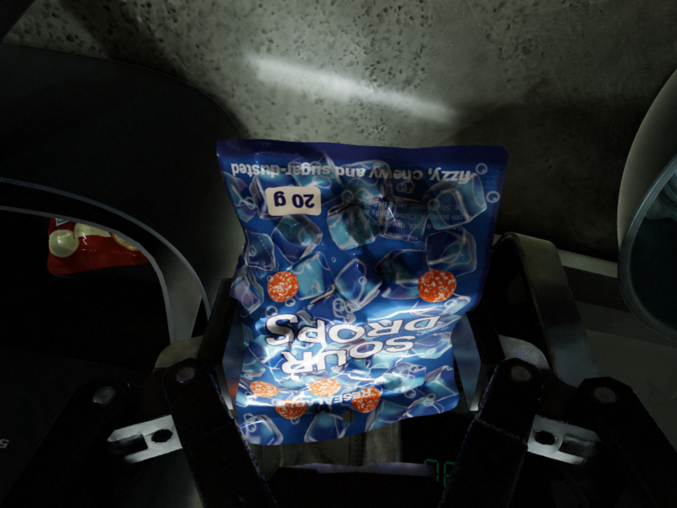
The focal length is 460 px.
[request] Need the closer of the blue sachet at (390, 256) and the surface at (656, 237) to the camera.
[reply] The blue sachet at (390, 256)
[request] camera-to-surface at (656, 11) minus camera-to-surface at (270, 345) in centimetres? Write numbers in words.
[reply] Fourteen centimetres
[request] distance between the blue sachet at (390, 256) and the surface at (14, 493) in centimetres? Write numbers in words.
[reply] Ten centimetres
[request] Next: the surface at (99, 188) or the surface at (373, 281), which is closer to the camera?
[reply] The surface at (373, 281)
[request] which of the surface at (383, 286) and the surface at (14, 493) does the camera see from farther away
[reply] The surface at (383, 286)
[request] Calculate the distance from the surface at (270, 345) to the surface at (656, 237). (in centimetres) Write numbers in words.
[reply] Thirty-three centimetres
